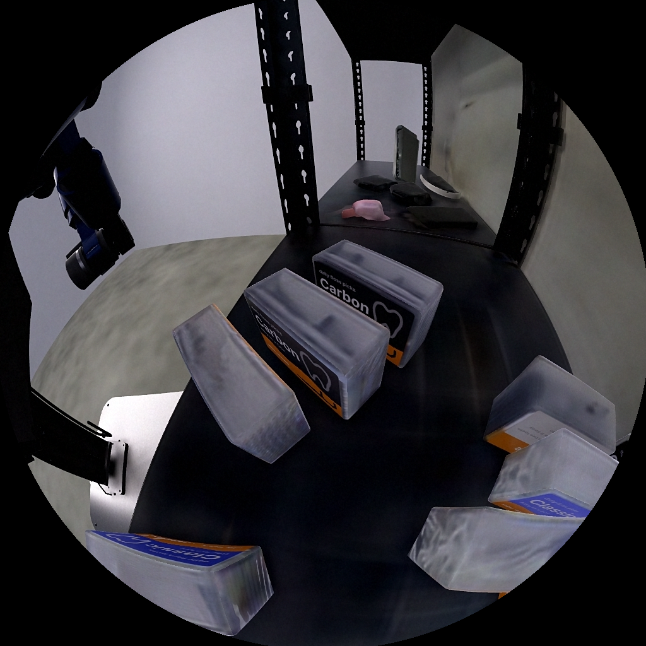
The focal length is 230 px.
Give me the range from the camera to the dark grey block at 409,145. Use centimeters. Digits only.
39.5

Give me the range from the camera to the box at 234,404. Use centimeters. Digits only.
8.3

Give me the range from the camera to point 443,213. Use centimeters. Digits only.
32.3

